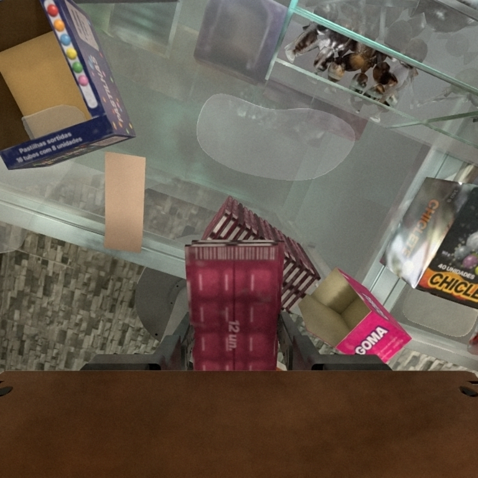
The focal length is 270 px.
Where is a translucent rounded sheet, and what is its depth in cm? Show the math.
Pixel: (305, 140)
Opposite edges: (196, 127), (349, 153)
Size in pixels = √((349 - 196)² + (153 - 127)²) = 155 px
True size ≈ 17.9 cm
Depth = focal length · true size / size in pixels = 270 · 17.9 / 155 = 31.2 cm
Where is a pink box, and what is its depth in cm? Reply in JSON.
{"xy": [340, 317], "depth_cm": 37.9}
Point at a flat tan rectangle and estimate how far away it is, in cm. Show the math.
Pixel: (129, 174)
Opposite edges: (124, 250), (125, 154)
Size in pixels = √((125 - 124)² + (250 - 154)²) = 96 px
True size ≈ 12.1 cm
Depth = focal length · true size / size in pixels = 270 · 12.1 / 96 = 34.0 cm
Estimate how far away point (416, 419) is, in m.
0.068
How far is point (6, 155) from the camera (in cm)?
26.4
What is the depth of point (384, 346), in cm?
27.8
